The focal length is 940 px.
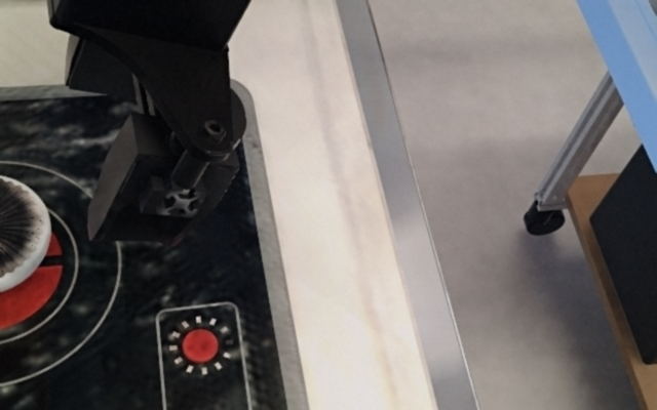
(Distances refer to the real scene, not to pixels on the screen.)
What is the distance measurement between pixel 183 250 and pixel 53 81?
0.318ft

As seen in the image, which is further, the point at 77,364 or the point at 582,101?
the point at 582,101

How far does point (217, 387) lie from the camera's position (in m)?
0.320

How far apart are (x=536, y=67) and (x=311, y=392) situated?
902 mm

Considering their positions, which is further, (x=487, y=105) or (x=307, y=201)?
(x=487, y=105)

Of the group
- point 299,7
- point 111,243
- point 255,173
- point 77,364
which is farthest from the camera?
point 299,7

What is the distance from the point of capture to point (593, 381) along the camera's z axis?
93.9 cm

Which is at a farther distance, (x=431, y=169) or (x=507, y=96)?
(x=507, y=96)

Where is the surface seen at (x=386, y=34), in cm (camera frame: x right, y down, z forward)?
(7.1, -20.9, 115.3)

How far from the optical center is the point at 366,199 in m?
0.375

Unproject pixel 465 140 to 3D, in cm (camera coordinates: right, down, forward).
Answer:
(15.7, -7.3, 108.1)

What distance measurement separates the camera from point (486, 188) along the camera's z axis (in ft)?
3.440

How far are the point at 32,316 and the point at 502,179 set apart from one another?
0.794m

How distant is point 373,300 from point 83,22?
165mm

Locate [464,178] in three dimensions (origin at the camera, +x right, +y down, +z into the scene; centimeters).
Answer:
(15.1, -2.9, 105.1)

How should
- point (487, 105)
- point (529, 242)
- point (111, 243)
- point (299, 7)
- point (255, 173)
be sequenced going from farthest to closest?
1. point (487, 105)
2. point (529, 242)
3. point (299, 7)
4. point (255, 173)
5. point (111, 243)

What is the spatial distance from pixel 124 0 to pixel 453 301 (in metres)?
0.773

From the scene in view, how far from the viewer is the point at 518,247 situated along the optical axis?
1.012m

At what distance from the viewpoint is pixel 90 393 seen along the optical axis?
31.3cm

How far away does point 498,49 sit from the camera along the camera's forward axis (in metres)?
1.166

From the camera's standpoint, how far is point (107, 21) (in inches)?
9.08

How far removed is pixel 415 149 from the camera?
3.491 feet

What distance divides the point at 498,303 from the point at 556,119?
0.268 metres
